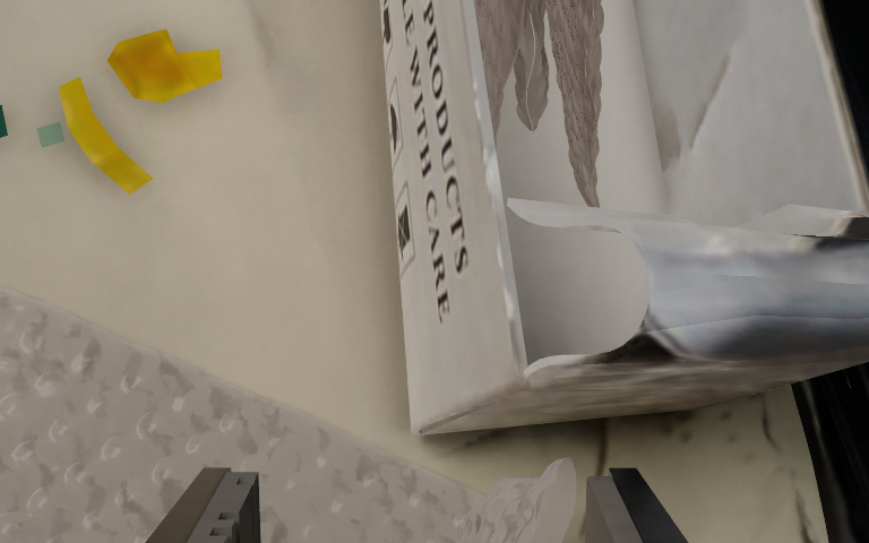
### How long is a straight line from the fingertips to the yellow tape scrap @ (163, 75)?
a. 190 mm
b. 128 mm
a.

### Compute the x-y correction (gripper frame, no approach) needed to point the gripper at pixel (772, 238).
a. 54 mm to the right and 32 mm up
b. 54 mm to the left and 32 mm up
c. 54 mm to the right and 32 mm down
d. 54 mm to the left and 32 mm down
a.

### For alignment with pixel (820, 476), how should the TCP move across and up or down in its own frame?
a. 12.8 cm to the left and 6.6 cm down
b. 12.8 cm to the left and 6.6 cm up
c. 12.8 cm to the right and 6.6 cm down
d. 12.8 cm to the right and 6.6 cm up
c.

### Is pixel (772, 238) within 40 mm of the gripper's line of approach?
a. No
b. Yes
a.

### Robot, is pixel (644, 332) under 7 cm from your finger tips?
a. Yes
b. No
a.

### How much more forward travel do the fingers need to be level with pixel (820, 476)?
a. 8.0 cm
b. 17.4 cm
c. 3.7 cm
b.

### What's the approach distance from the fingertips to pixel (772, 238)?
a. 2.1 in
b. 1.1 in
b.

